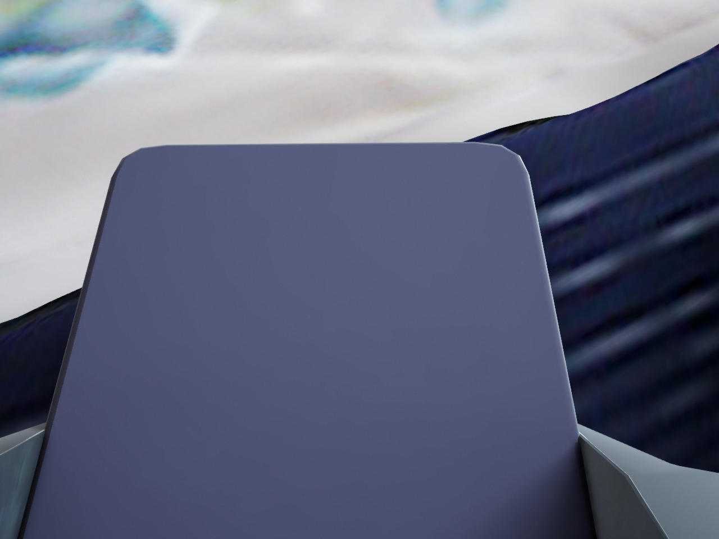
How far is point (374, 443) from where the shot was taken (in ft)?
0.385

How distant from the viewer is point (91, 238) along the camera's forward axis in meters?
0.223

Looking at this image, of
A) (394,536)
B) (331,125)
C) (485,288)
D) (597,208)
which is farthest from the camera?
(331,125)

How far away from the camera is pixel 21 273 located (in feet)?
0.700

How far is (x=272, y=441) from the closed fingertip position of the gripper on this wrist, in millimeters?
19

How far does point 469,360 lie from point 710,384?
0.074 m

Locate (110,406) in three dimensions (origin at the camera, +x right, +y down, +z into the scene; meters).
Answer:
(-0.035, 0.019, 0.122)

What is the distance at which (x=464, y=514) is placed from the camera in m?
0.111

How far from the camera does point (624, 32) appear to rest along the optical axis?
27.3 cm

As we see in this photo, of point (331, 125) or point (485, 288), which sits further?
point (331, 125)

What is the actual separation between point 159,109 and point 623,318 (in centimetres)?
15.3

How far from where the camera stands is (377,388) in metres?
0.123

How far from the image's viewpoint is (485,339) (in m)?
0.129

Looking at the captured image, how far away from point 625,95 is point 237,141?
0.360 ft

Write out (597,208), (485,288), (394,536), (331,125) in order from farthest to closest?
(331,125) → (597,208) → (485,288) → (394,536)

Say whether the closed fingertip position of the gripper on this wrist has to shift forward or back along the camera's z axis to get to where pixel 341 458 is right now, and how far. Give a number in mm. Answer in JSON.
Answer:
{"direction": "back", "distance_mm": 20}

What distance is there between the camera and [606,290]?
18.5cm

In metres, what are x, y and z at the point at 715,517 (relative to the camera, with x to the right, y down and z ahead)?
(0.036, 0.025, 0.087)

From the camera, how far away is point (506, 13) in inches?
11.31

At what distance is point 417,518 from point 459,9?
0.218m

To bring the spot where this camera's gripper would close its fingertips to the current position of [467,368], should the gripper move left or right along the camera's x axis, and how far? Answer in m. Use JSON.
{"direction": "right", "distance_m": 0.023}

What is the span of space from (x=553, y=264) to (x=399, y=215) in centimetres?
5.5

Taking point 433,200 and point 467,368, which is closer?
point 467,368

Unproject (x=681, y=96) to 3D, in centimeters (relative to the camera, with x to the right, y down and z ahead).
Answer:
(7.8, -4.2, 20.7)

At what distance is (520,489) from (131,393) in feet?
0.183

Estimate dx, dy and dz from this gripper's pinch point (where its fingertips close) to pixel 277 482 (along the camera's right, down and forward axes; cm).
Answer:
(-0.4, 0.4, -2.2)

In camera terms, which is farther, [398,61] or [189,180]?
[398,61]
